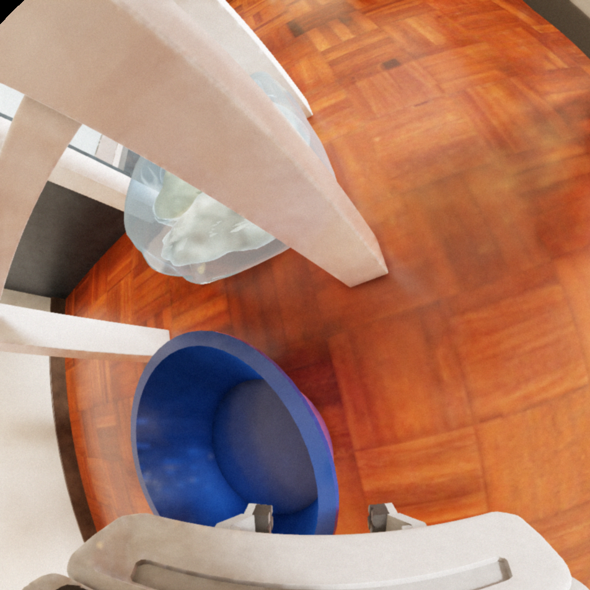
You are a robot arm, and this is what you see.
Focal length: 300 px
Pointing the fingers straight at the spot at [323, 354] calls for a shift of 0.5 cm right and 10.5 cm up.
The forward distance from the fingertips along the gripper's pointing direction to the spot at [567, 156] is 1.8 cm.
The gripper-frame move from the fingertips to the spot at [471, 505] is 15.1 cm right, 5.3 cm down and 7.5 cm forward.
In the plane at right angles to the fingers, the tool must move to align with the spot at [567, 156] by 28.5 cm right and 31.4 cm up.
